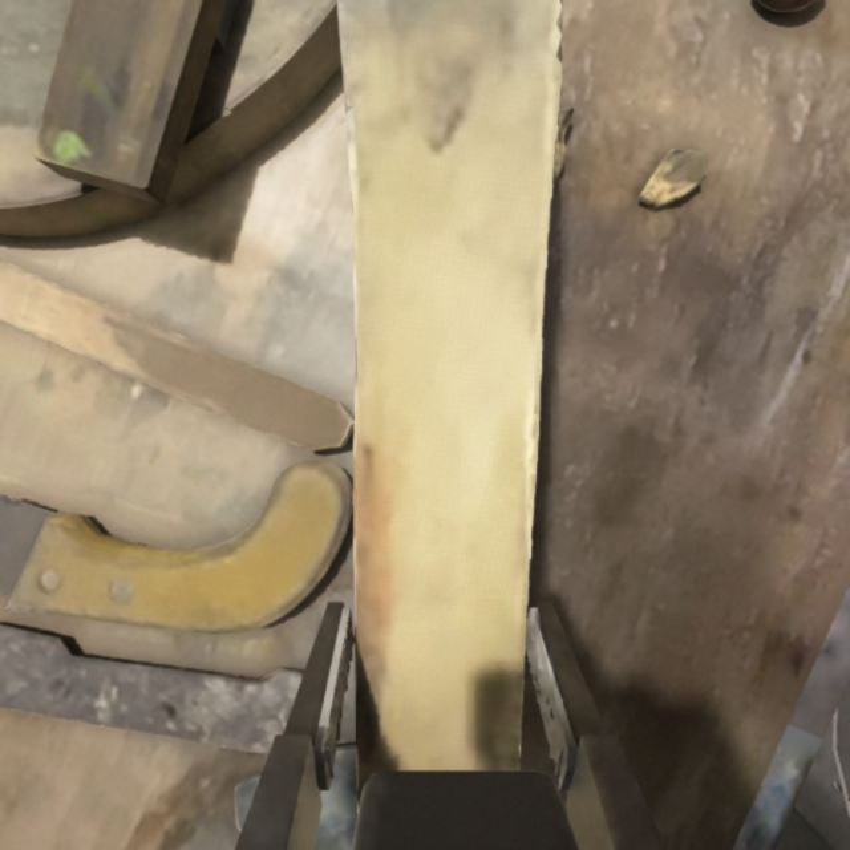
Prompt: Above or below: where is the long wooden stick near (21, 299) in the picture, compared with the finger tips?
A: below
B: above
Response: B: above

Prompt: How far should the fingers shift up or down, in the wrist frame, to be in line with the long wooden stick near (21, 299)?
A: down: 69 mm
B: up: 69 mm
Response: B: up: 69 mm

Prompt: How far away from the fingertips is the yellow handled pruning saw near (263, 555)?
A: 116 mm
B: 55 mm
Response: A: 116 mm

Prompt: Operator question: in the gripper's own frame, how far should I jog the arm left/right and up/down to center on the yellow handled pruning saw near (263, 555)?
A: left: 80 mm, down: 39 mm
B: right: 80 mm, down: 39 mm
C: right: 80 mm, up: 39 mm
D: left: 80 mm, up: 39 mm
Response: A: left: 80 mm, down: 39 mm

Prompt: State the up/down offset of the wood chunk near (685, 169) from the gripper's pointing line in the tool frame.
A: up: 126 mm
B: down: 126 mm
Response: A: up: 126 mm

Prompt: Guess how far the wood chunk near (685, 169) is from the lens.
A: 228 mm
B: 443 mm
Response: A: 228 mm

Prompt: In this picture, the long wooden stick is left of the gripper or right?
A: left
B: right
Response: A: left

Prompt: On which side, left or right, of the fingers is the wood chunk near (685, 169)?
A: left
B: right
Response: B: right

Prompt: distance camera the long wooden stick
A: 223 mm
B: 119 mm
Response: A: 223 mm

